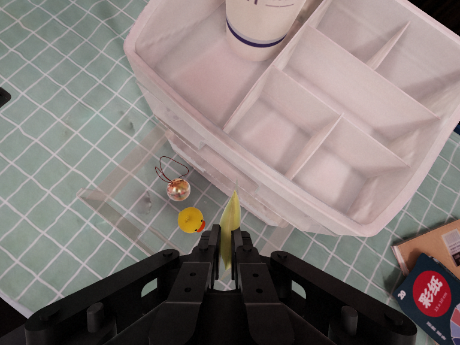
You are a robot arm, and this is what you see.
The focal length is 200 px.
Prompt: Give your best guess for how wide the round yellow rubber chick at [194, 223] is. Measure in inches. Answer in JSON.
Response: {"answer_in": 1.2}

Prompt: Not the pixel distance, the real one: how far is the shiny round bell at [176, 185] from the yellow candy packet at [232, 211] (inches)? Answer in JSON.
Response: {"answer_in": 4.8}

